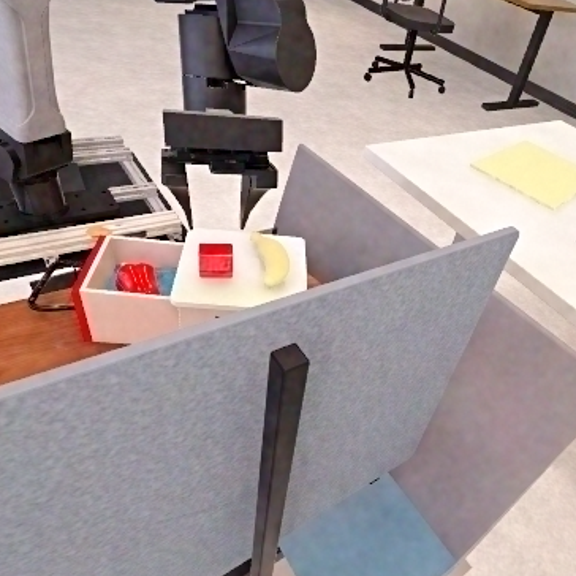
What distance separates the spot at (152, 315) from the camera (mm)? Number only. 621
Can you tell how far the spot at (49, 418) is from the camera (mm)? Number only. 271
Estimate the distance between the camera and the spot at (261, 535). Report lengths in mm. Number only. 491
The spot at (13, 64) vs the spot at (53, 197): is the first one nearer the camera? yep
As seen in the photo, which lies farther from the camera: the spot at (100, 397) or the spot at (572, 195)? spot at (572, 195)
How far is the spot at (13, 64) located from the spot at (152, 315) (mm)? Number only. 321
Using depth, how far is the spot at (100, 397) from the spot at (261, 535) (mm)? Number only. 296
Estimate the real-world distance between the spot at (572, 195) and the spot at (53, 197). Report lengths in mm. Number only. 968
